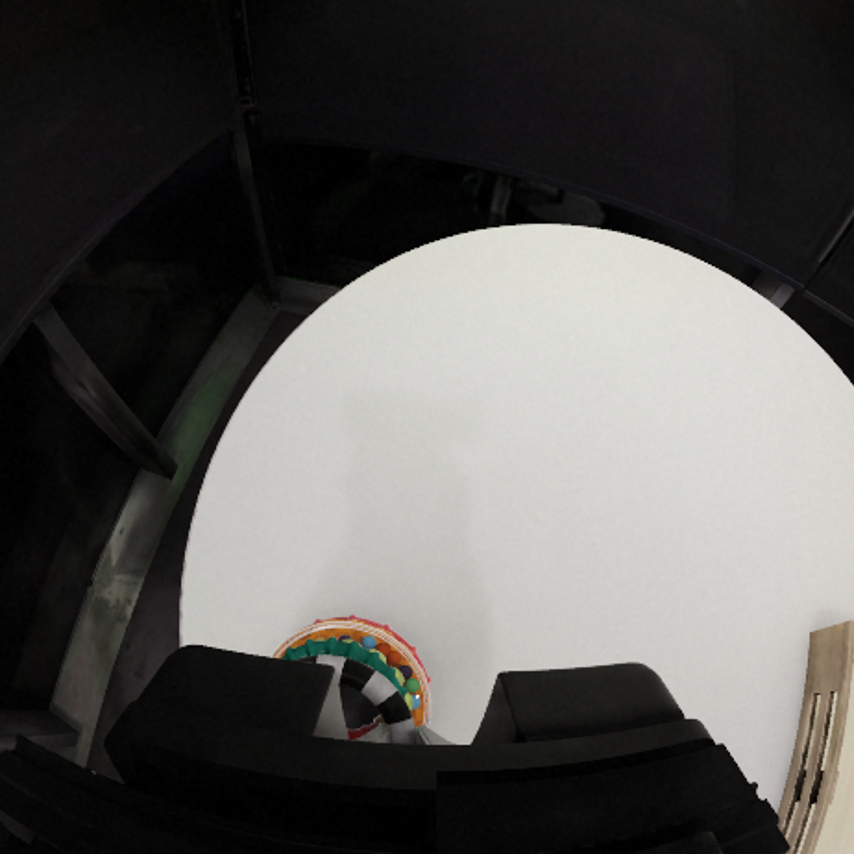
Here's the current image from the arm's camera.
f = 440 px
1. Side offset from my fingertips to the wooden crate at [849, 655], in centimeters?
37.1 to the right
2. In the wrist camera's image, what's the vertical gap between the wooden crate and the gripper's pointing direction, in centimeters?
9.6 down
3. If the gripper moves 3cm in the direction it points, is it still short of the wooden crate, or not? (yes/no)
Yes
